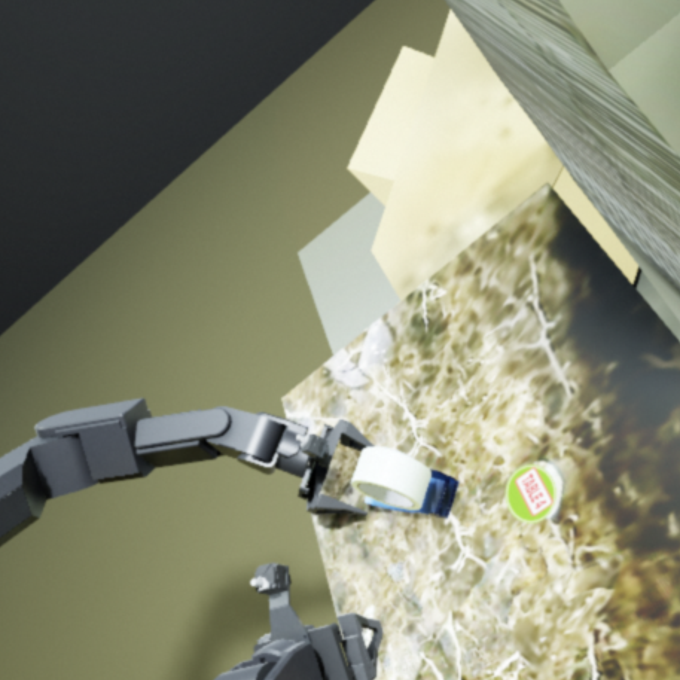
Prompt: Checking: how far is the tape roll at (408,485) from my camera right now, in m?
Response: 1.16 m

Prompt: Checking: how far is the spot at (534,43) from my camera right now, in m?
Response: 0.79 m

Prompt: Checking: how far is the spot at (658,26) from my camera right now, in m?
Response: 0.62 m

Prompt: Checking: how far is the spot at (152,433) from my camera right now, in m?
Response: 1.32 m

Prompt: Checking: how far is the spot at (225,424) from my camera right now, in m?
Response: 1.29 m

